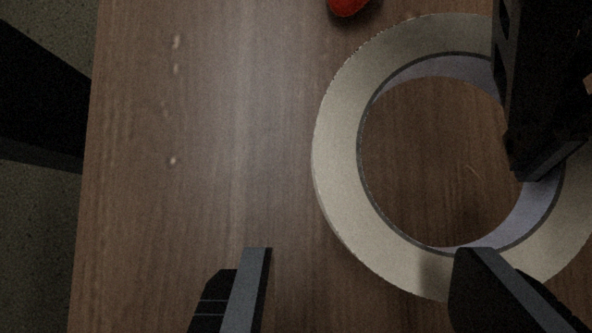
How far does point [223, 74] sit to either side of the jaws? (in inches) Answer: Estimate: 2.8 inches to the left.
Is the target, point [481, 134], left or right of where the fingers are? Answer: Right, as far as I can tell.
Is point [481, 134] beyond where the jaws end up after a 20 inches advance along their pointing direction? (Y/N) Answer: N
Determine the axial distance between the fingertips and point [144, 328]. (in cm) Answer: 13.4 centimetres.
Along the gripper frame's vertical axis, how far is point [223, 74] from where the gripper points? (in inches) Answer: It's 1.3 inches up in the gripper's frame.
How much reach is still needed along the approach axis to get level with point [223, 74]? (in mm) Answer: Something like 214 millimetres.
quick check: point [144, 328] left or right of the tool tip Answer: The answer is left.
